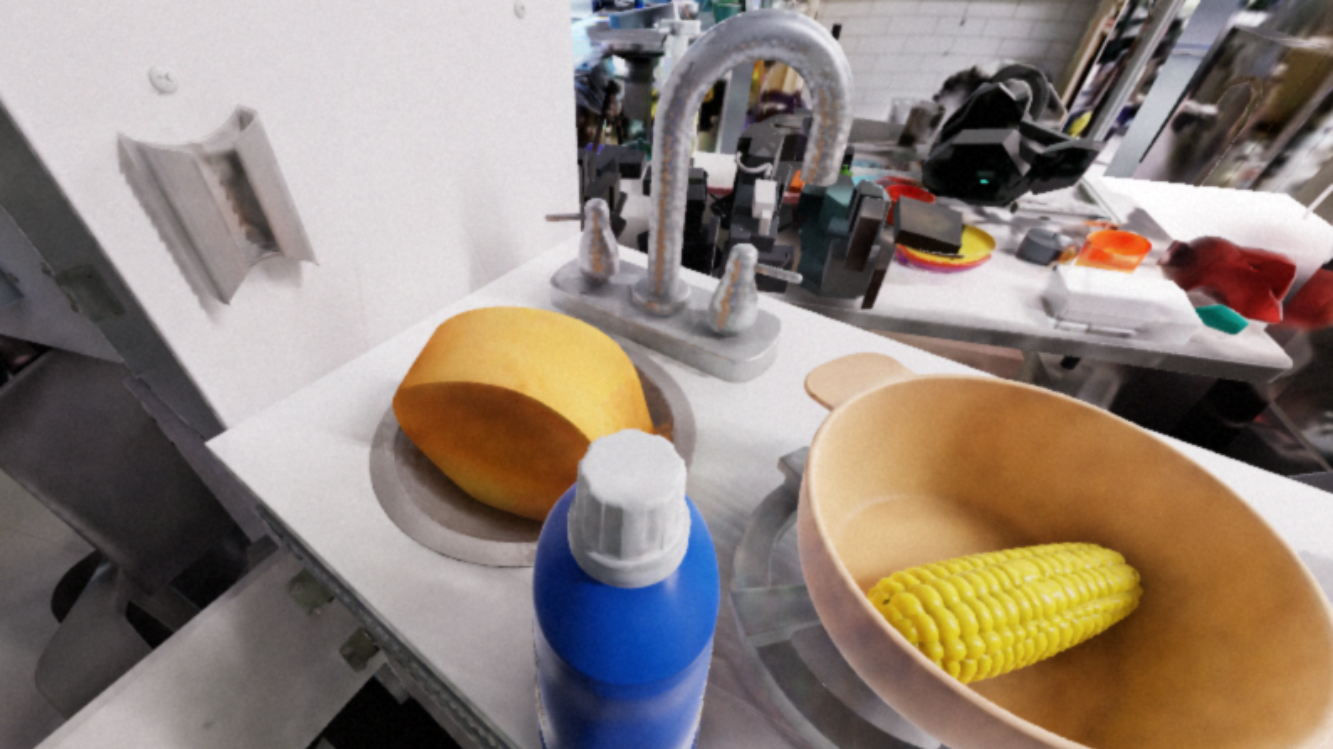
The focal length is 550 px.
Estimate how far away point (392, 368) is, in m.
0.322
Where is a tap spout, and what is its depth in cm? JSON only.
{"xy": [721, 46], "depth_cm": 24.7}
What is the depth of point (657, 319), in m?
0.331
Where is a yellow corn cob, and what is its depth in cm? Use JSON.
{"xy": [1080, 602], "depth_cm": 15.0}
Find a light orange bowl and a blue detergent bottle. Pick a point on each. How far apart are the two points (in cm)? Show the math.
Light orange bowl: pixel (1207, 684), depth ≈ 14.3 cm
Blue detergent bottle: pixel (590, 677), depth ≈ 10.8 cm
Difference across the image ≈ 16.0 cm
Depth difference = 14.3 − 10.8 = 3.5 cm
Straight-line distance = √(difference across the image² + depth difference²) = √(16.0² + 3.5²) = 16.4 cm
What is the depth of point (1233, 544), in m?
0.149
